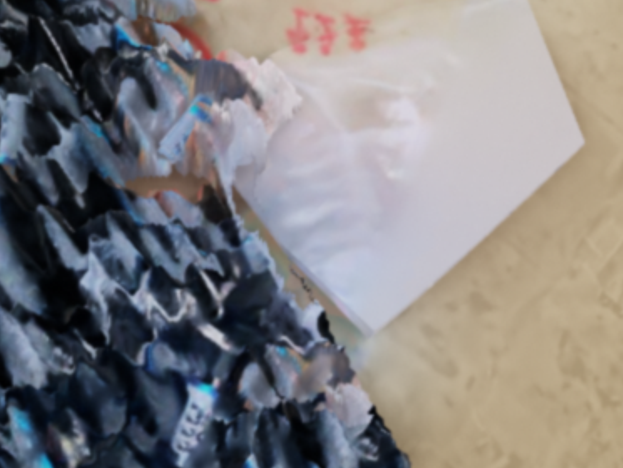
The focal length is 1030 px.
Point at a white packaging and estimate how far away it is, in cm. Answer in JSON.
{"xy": [436, 169], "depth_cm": 49.5}
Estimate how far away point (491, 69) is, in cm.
52.5
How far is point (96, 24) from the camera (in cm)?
47.5
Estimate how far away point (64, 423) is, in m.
0.39
